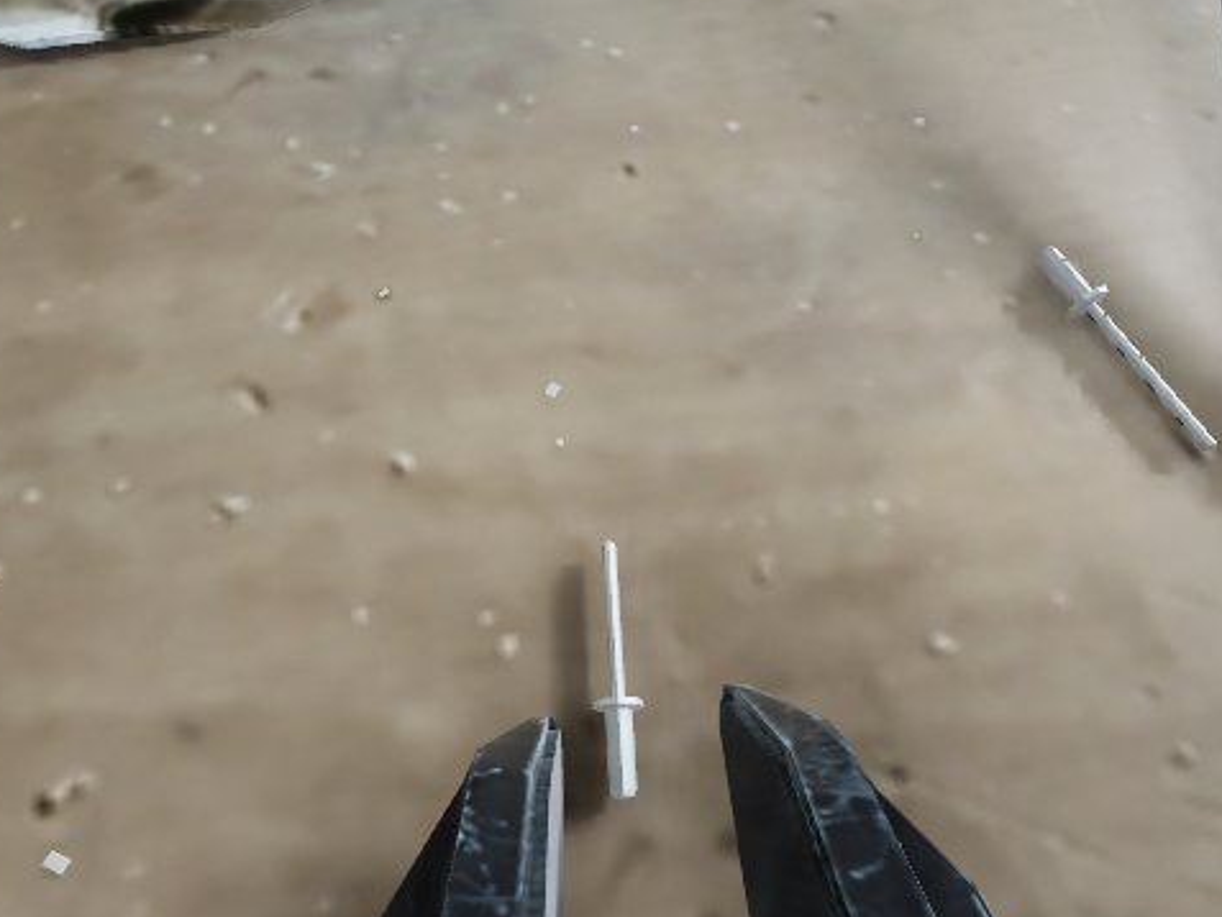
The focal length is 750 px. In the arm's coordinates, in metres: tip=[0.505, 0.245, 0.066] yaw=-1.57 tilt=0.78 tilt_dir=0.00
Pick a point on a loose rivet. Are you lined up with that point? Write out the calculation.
Loose rivet: at (1077, 298)
Going straight down, the gripper lands at: (632, 733)
Offset right in the picture ≈ 0.089 m
Offset up in the picture ≈ 0.078 m
Picture right, in the arm's axes = (cos(yaw), sin(yaw)) = (cos(-1.57), sin(-1.57)) = (0.001, -1.000)
Picture up, in the arm's axes = (-sin(yaw), cos(yaw)) = (1.000, 0.001)
Move = offset right × picture right + offset up × picture up = 0.089 × (0.001, -1.000) + 0.078 × (1.000, 0.001) = (0.078, -0.089) m
Goal = tip + move = (0.505, 0.245) + (0.078, -0.089) = (0.583, 0.156) m
Length of the move = √(0.078² + (-0.089)²) = 0.118 m
Lined up (within 0.02 m)? 0.118 ≥ 0.02, so no
